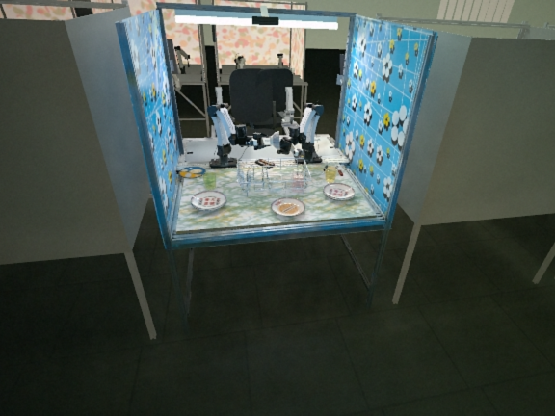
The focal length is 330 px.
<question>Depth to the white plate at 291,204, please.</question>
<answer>1.95 metres</answer>
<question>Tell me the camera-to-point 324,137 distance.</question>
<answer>2.90 metres</answer>
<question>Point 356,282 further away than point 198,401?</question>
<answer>yes</answer>
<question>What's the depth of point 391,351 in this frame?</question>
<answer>1.99 metres</answer>
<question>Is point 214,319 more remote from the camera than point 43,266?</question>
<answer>no</answer>
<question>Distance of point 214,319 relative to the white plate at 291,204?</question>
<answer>0.93 metres</answer>
